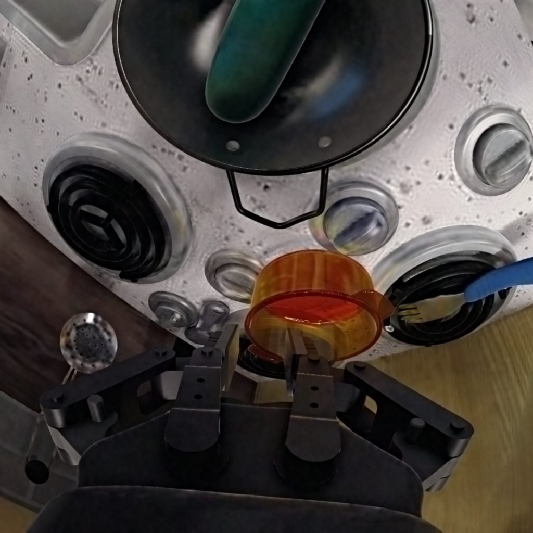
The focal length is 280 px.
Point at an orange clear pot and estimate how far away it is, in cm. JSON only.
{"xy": [347, 327], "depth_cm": 20.0}
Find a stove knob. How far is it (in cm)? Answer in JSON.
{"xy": [353, 225], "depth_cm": 14.6}
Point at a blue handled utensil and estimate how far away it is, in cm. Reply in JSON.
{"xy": [510, 274], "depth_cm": 12.7}
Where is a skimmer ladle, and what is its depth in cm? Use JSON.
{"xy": [80, 344], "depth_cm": 17.3}
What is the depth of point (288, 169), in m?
0.088
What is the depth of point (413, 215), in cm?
14.6
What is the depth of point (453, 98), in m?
0.094
